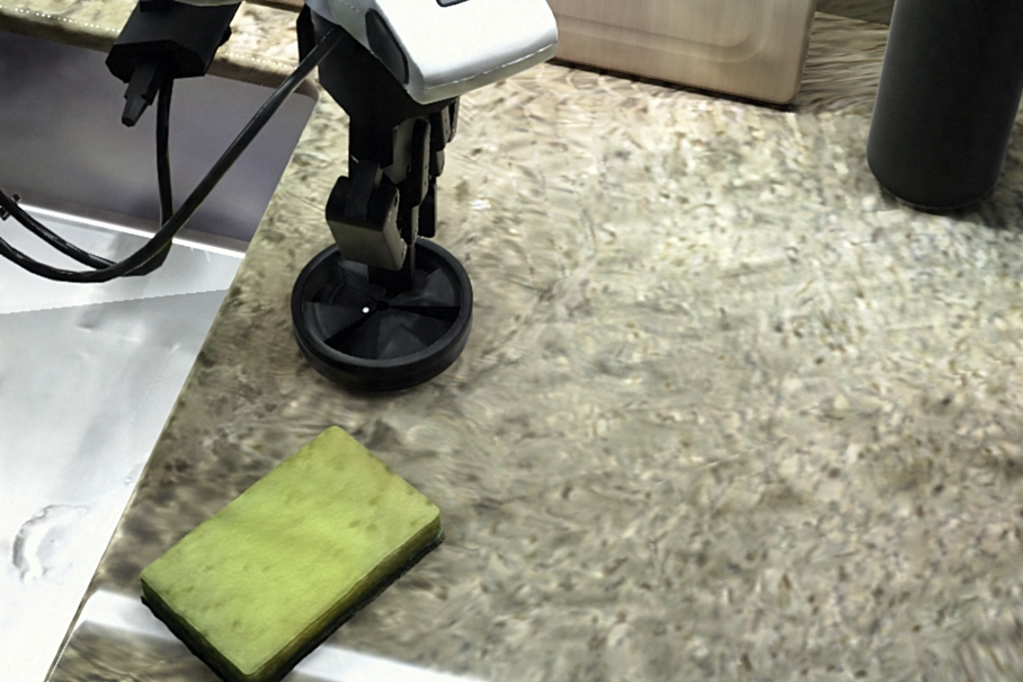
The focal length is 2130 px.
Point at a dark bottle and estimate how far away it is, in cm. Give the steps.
Location: (960, 54)
Endpoints: (878, 82), (1017, 110)
Span in the image = sqrt((1017 - 878)^2 + (110 - 82)^2) = 142 px
True span ≈ 6.9 cm
Distance from the camera = focal length * true span / span in the image = 2130 * 6.9 / 142 = 103.5 cm
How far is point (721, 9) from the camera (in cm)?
109.1
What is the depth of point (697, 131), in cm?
111.4
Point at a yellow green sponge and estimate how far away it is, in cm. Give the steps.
Location: (263, 545)
Endpoints: (187, 647), (391, 470)
Span in the image = sqrt((391 - 187)^2 + (647 - 470)^2) = 270 px
True span ≈ 11.8 cm
Distance from the camera = focal length * true span / span in the image = 2130 * 11.8 / 270 = 93.1 cm
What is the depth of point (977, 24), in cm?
98.2
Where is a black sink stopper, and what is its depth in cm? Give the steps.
Location: (339, 312)
Endpoints: (292, 323), (473, 308)
Span in the image = sqrt((473 - 292)^2 + (323 - 308)^2) = 182 px
True span ≈ 8.5 cm
Distance from the camera = focal length * true span / span in the image = 2130 * 8.5 / 182 = 99.5 cm
